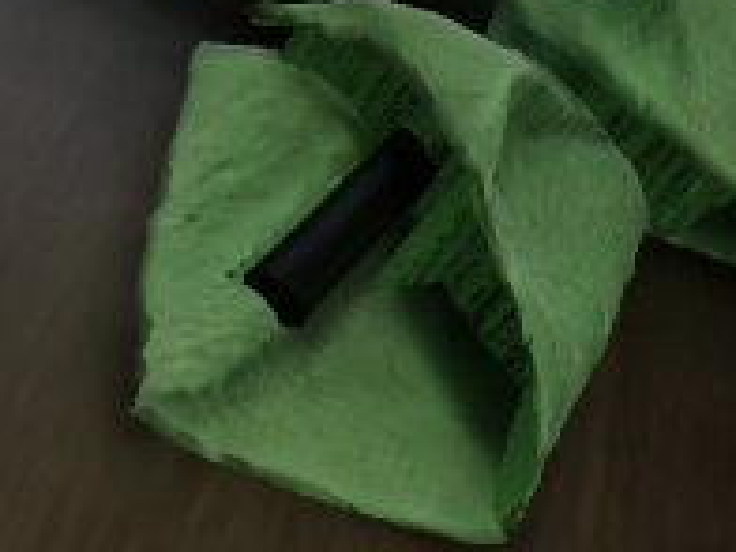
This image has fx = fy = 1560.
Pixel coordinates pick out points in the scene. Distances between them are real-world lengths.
[request] Estimate the distance that separates pixel x=178, y=482 and pixel x=429, y=249.
[reply] Approximately 0.046 metres.
[request] Now find how far pixel x=351, y=426 is from pixel x=711, y=291.
[reply] Approximately 0.085 metres.
[request] Depth estimate for pixel x=197, y=384, please.
[reply] Approximately 0.179 metres.
[request] Tell me the distance from the viewpoint to pixel x=429, y=249.
[reply] Approximately 0.201 metres.
[request] How far off is pixel x=189, y=317 from pixel x=197, y=384?
[reply] Approximately 0.008 metres.
[request] In this picture, how far from the camera is pixel x=711, y=291?
[reply] Approximately 0.251 metres.
[request] Tell me the distance from the camera to pixel x=189, y=317.
[reply] Approximately 0.183 metres.
[request] What's the depth to pixel x=591, y=174?
[reply] Approximately 0.213 metres.
